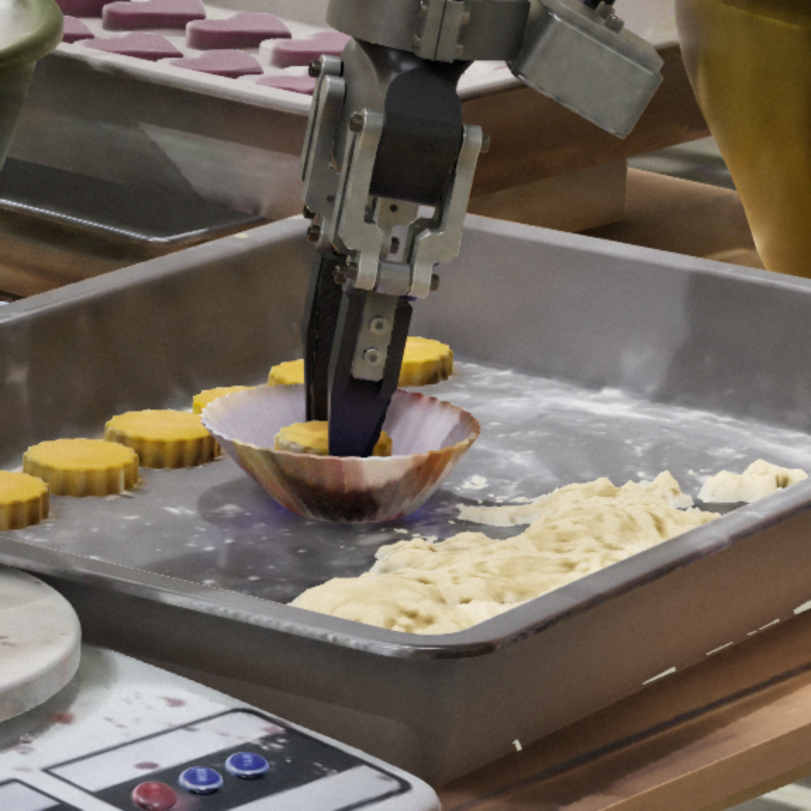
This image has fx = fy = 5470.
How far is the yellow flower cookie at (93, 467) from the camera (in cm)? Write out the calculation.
Real size ≈ 3.6 cm
Edges: (22, 467), (137, 467)
Size in the image = 137 − 22 = 115 px
Depth = focal length × real size ÷ size in the image = 5470 × 3.6 ÷ 115 = 171.2 cm
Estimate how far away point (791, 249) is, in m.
1.958
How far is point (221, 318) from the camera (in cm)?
182.7
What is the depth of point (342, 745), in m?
1.442
